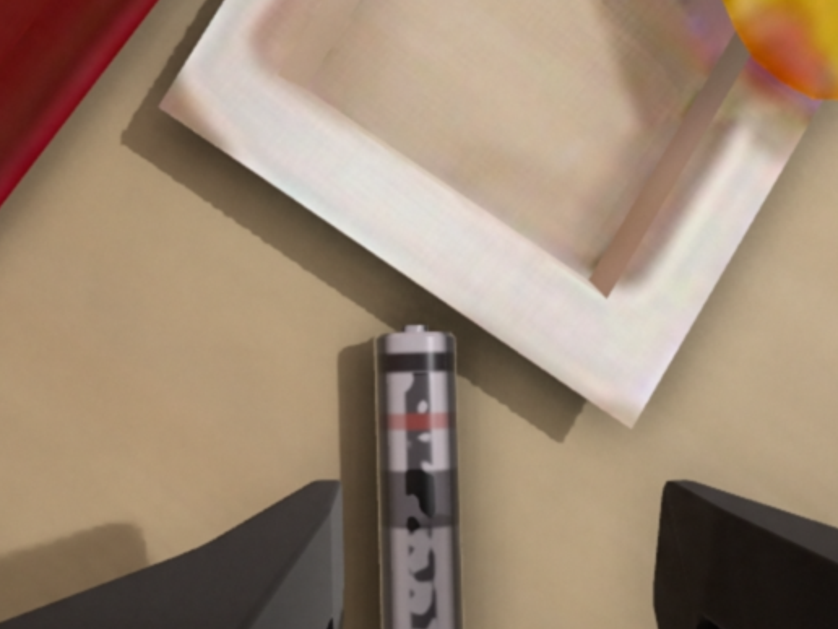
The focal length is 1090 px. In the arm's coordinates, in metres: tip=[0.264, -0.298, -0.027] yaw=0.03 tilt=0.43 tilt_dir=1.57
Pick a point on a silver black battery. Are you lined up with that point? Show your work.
Silver black battery: pixel (426, 620)
Where the gripper would land: (471, 502)
Gap right in the picture ≈ -0.006 m
Gap up in the picture ≈ -0.013 m
Picture right, in the arm's axes = (cos(yaw), sin(yaw)) = (cos(0.03), sin(0.03)) = (1.000, 0.030)
Picture up, in the arm's axes = (-sin(yaw), cos(yaw)) = (-0.030, 1.000)
Move = gap right * picture right + gap up * picture up = -0.006 * (1.000, 0.030) + (-0.013) * (-0.030, 1.000) = (-0.006, -0.013) m
Goal = tip + move = (0.264, -0.298) + (-0.006, -0.013) = (0.258, -0.311) m
Length of the move = sqrt((-0.006)^2 + (-0.013)^2) = 0.014 m
Lined up (within 0.02 m)? 0.014 < 0.02, so yes
